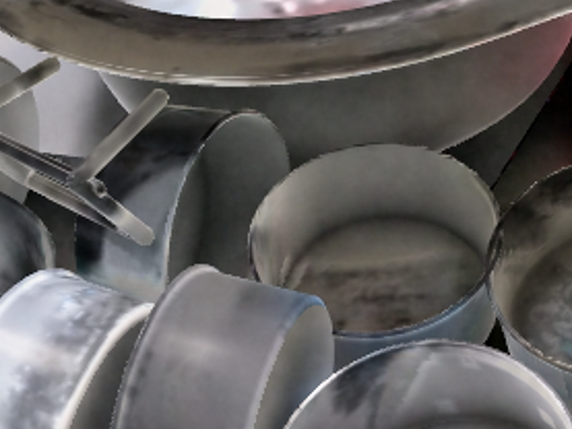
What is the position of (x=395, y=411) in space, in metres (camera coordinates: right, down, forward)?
(0.016, 0.028, 0.166)

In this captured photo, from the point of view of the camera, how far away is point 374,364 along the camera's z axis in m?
0.158

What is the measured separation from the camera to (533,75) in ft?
0.697

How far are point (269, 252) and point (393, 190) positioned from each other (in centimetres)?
2.6

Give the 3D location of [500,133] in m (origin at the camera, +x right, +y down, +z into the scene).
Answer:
(0.042, -0.016, 0.226)

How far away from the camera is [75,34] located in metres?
0.183

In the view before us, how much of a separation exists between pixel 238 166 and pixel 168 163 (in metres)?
0.034

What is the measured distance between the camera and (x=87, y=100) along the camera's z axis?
0.252 metres

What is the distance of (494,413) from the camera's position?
164 millimetres

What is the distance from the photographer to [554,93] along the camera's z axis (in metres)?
0.232

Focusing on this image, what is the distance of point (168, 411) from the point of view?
0.151 meters

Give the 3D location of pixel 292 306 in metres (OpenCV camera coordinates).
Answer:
(0.001, 0.013, 0.160)

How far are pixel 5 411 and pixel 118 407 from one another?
1.6 centimetres

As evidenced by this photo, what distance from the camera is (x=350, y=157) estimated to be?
20.5 centimetres

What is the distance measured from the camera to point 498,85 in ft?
0.673
